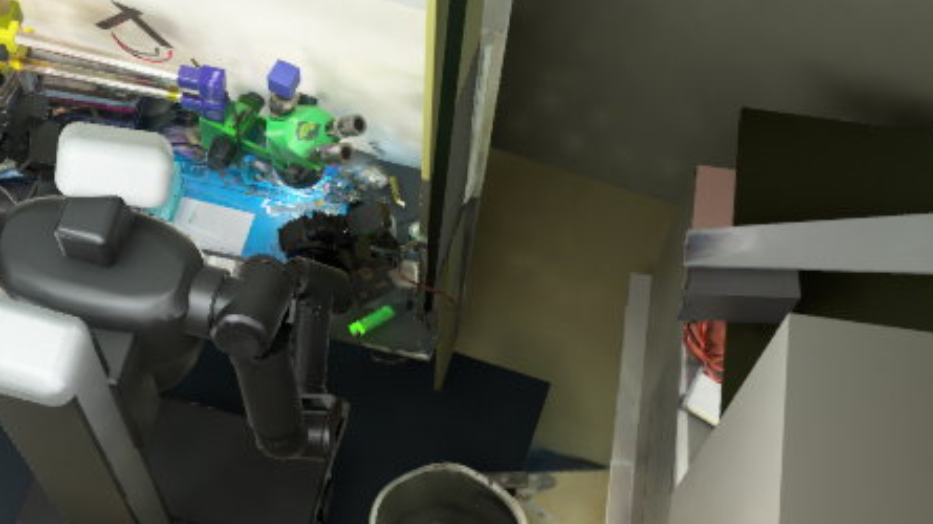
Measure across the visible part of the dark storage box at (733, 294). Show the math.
Actual span ≈ 19.8 cm
Opposite edges: (681, 292), (800, 297)
Span in pixels = √((800 − 681)² + (297 − 292)²) = 119 px
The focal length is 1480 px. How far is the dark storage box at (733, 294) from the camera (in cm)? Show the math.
Distance = focal length × actual span / span in pixels = 1480 × 19.8 / 119 = 246.3 cm
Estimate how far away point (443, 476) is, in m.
3.213
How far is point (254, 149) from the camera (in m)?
2.616
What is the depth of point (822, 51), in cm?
296.7
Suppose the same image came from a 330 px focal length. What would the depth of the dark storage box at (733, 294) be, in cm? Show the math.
Distance = focal length × actual span / span in pixels = 330 × 19.8 / 119 = 54.9 cm
